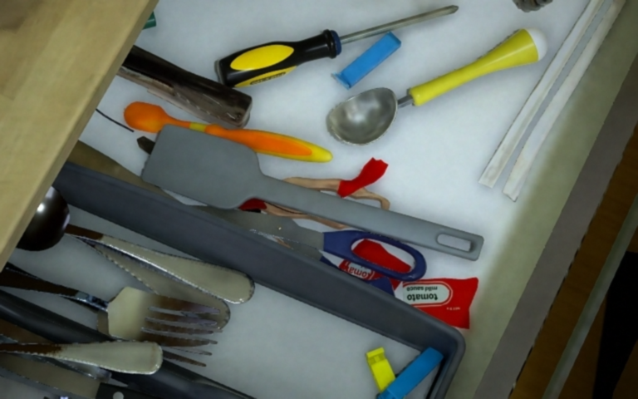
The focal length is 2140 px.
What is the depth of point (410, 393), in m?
1.552
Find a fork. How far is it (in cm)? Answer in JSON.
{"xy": [128, 306], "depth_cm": 156.8}
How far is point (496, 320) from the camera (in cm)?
158.5
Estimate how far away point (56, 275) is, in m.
1.583
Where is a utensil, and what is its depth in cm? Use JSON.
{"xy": [343, 185], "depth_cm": 161.3}
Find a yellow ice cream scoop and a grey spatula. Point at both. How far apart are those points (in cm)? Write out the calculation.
Yellow ice cream scoop: pixel (375, 117), depth ≈ 163.9 cm
Grey spatula: pixel (188, 175), depth ≈ 160.8 cm
Offset in the image plane ≈ 14.8 cm
Depth offset = 163.9 - 160.8 = 3.1 cm
Distance = sqrt(offset in the image plane^2 + depth offset^2) = sqrt(14.8^2 + 3.1^2) = 15.1 cm
